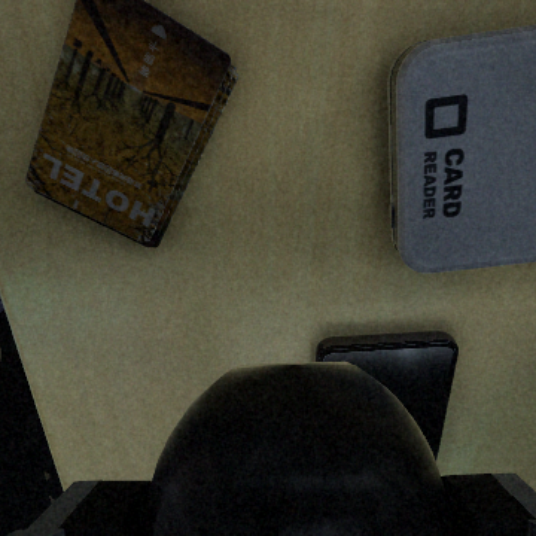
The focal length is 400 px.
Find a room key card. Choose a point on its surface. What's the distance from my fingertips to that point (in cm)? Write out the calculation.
Where the fingertips would meet: pixel (296, 506), depth ≈ 8.4 cm
Room key card: pixel (151, 103), depth ≈ 15.1 cm
Forward = object depth - fingertip depth = 15.1 - 8.4 = 6.7 cm
Right of the fingertips ≈ -5.5 cm
Down from the fingertips ≈ -11.2 cm
Distance = √(forward² + right² + down²) = √(6.7² + (-5.5)² + (-11.2)²) = 14.2 cm
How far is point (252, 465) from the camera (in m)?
0.056
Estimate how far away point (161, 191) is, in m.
0.166
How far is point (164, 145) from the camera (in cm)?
15.8
